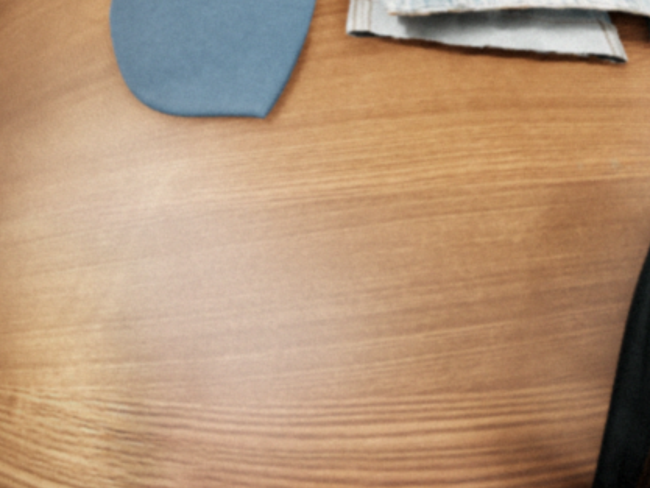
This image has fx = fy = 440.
Relative to point (563, 471), point (384, 49) is further back by 7.1 cm.
The camera's distance to point (80, 337) comes out to 27.2 cm.
Point (293, 424) sits 23.8 cm from the camera.
In this photo, of point (479, 208) and point (50, 36), the one closer to the camera is point (479, 208).
The camera sees point (298, 320) at a depth of 25.0 cm.
The direct distance between point (293, 424) and point (479, 208) works out to 16.6 cm.
The direct distance between point (80, 337) and point (563, 471) works out to 32.3 cm.
